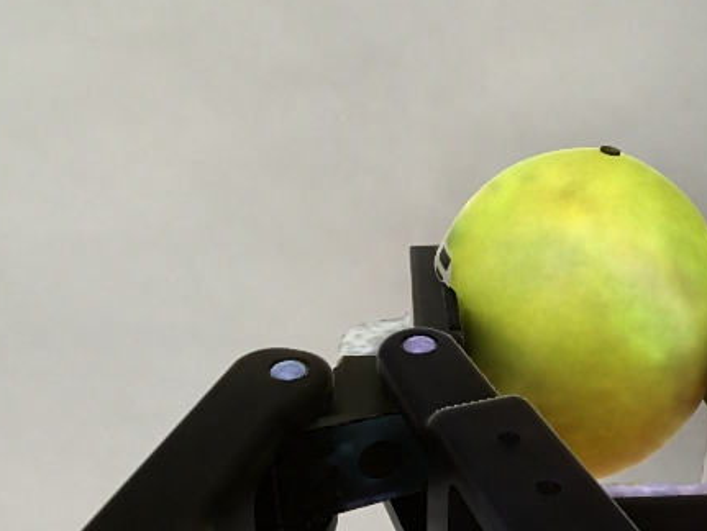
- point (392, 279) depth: 246 mm
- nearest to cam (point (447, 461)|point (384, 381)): Point (447, 461)
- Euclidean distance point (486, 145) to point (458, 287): 86 mm
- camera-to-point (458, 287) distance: 141 mm
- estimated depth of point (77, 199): 250 mm
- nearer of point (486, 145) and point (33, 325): Point (486, 145)
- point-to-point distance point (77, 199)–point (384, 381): 160 mm
